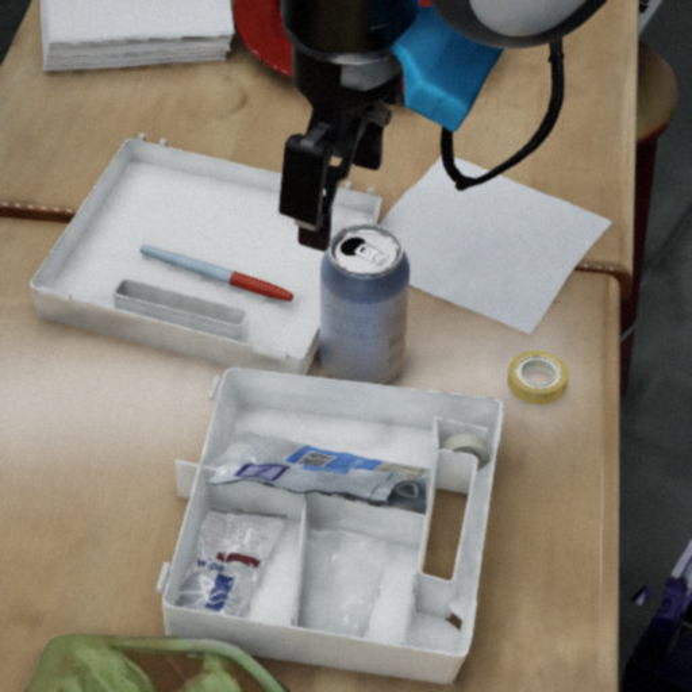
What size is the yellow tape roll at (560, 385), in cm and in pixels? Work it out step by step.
Physical span ≈ 4.5 cm
Opposite edges: (508, 377), (567, 377)
Apparent span = 567 - 508 = 59 px
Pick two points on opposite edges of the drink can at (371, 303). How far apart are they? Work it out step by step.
Physical span ≈ 6.5 cm
Opposite edges: (320, 303), (407, 304)
Apparent span = sqrt((407 - 320)^2 + (304 - 303)^2) = 87 px
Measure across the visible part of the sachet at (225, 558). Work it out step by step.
Physical span ≈ 5.0 cm
Opposite edges: (194, 548), (262, 571)
Apparent span = sqrt((262 - 194)^2 + (571 - 548)^2) = 72 px
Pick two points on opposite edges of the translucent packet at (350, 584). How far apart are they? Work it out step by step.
Physical span ≈ 3.4 cm
Opposite edges: (329, 579), (378, 591)
Apparent span = sqrt((378 - 329)^2 + (591 - 579)^2) = 50 px
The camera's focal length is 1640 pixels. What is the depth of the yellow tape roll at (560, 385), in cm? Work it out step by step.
Depth = focal length * physical span / apparent span = 1640 * 4.5 / 59 = 125.1 cm
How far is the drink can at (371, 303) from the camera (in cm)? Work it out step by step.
Depth = focal length * physical span / apparent span = 1640 * 6.5 / 87 = 122.5 cm
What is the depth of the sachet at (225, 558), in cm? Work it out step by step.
Depth = focal length * physical span / apparent span = 1640 * 5.0 / 72 = 113.9 cm
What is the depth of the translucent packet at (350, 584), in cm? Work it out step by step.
Depth = focal length * physical span / apparent span = 1640 * 3.4 / 50 = 111.5 cm
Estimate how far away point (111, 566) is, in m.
1.136
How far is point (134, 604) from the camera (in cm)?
111.5
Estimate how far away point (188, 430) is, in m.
1.225
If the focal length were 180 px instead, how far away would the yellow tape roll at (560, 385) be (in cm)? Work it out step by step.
Depth = focal length * physical span / apparent span = 180 * 4.5 / 59 = 13.7 cm
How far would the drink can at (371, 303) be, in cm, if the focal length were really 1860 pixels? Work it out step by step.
Depth = focal length * physical span / apparent span = 1860 * 6.5 / 87 = 139.0 cm
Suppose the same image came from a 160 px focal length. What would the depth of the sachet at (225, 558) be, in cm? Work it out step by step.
Depth = focal length * physical span / apparent span = 160 * 5.0 / 72 = 11.1 cm
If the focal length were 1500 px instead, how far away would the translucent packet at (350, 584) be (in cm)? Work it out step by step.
Depth = focal length * physical span / apparent span = 1500 * 3.4 / 50 = 102.0 cm
